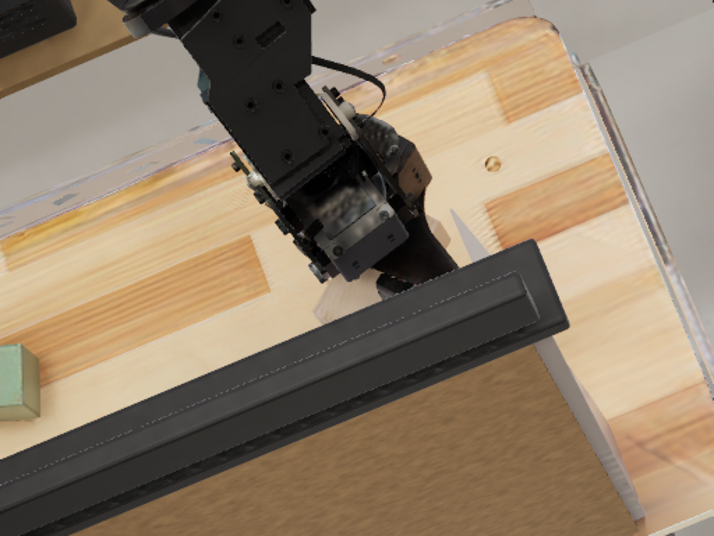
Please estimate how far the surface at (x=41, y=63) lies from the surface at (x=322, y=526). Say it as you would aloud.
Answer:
eighty centimetres
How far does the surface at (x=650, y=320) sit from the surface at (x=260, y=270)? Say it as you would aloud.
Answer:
nineteen centimetres
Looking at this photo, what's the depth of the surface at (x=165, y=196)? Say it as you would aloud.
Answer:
one hundred thirty-two centimetres
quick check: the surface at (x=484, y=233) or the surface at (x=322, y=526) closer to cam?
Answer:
the surface at (x=322, y=526)
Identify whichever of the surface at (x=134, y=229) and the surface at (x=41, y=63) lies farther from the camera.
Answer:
the surface at (x=41, y=63)
